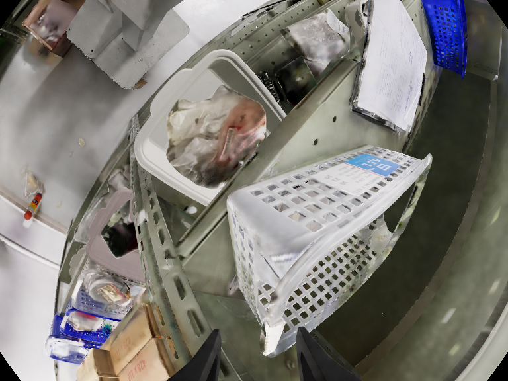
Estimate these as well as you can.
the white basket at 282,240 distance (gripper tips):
6 cm
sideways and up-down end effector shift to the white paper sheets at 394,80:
right: 23 cm; up: 22 cm
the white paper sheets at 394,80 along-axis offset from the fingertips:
21 cm
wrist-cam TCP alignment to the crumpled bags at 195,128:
left: 11 cm; up: 13 cm
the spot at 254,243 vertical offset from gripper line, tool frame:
up: 4 cm
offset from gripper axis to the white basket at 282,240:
right: 1 cm; up: 5 cm
